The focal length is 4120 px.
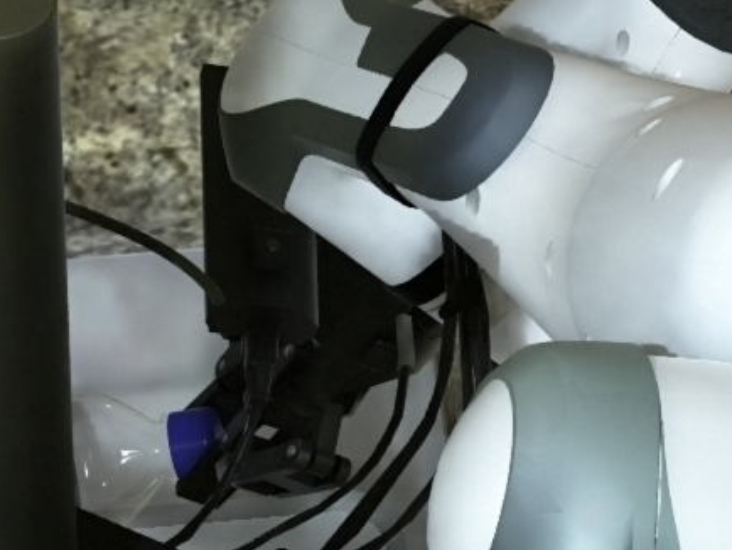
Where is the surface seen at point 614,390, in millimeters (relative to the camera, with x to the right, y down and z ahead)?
(69, 32, 1143)

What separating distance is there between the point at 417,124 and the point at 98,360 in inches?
21.93

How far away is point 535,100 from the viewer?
1.34m

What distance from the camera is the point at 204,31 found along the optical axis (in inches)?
75.47

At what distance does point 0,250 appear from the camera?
1.05 meters

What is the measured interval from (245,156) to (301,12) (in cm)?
5.7

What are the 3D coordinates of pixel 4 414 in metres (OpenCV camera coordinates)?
(-0.097, 0.037, 1.108)

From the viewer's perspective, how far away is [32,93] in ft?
3.32

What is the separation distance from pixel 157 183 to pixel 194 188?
0.02 metres

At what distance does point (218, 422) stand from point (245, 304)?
0.643 feet

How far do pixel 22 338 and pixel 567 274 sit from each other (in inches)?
10.46

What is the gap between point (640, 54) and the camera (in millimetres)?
1550

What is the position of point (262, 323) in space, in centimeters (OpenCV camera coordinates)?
(-4.1, 1.9, 161.1)

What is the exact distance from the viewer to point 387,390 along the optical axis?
1944 millimetres

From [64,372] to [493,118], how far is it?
0.28 meters

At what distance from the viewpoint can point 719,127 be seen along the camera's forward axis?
125.1cm

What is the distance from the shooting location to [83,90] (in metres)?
1.89

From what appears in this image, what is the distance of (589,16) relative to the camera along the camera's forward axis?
1.57 metres
